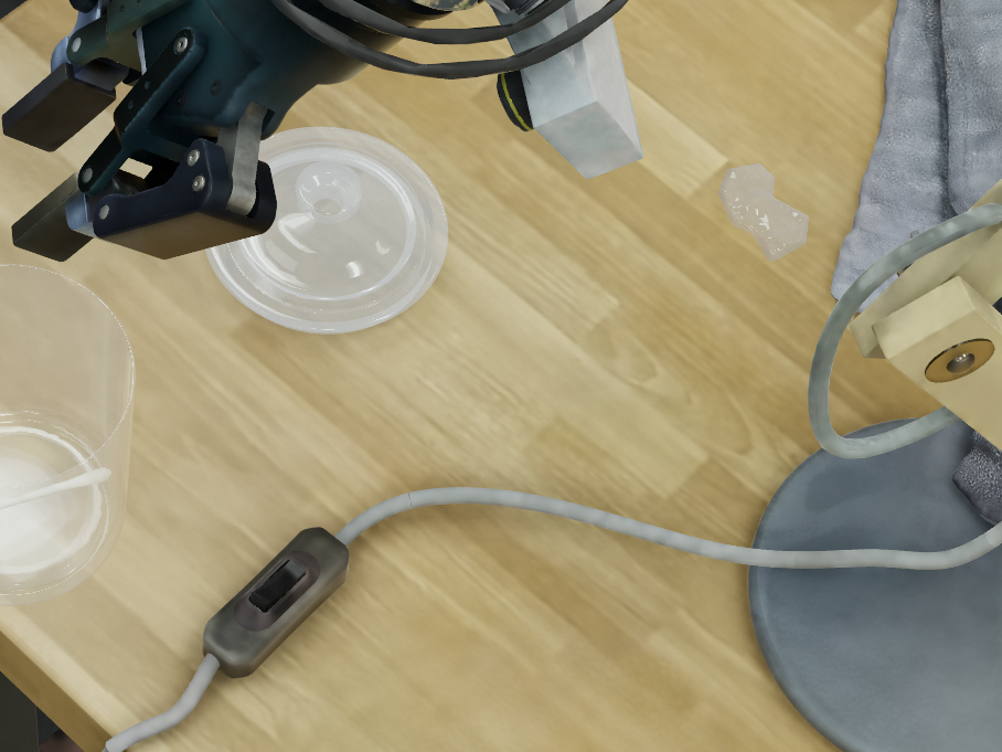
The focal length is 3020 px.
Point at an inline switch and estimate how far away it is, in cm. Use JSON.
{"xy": [287, 596], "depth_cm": 105.2}
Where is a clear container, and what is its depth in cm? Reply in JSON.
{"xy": [20, 444], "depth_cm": 108.7}
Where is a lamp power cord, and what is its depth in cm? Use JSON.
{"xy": [919, 562], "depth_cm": 102.8}
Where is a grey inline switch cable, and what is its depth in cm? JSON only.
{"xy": [195, 694], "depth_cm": 104.6}
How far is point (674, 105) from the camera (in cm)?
120.1
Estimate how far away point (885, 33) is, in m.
1.23
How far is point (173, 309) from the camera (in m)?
1.13
